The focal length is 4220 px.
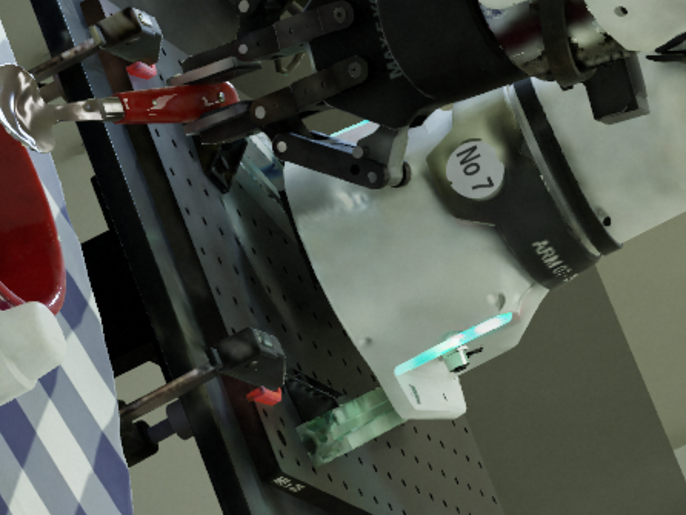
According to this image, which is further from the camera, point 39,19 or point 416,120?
point 39,19

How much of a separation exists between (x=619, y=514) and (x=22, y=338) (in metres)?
1.317

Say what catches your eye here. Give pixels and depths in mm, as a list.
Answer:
- red handled spoon (13,111): 1792 mm

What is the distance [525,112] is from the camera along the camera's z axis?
2373 mm

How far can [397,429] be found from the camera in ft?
8.367

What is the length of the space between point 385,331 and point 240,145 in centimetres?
14.2

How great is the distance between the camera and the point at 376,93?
72.28 inches

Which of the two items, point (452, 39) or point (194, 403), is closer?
point (452, 39)

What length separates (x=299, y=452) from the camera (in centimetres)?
232.3

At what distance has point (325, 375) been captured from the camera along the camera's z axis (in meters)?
2.451

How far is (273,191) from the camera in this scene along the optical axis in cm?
249.5

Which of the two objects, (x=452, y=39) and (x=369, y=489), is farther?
(x=369, y=489)

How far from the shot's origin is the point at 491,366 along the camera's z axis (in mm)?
2935

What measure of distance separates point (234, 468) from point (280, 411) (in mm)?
92

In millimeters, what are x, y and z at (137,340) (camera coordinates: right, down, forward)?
(-115, 47, 2364)

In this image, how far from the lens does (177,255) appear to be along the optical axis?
2322 millimetres

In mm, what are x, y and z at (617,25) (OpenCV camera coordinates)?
(114, -97, 1752)

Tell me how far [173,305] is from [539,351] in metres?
0.867
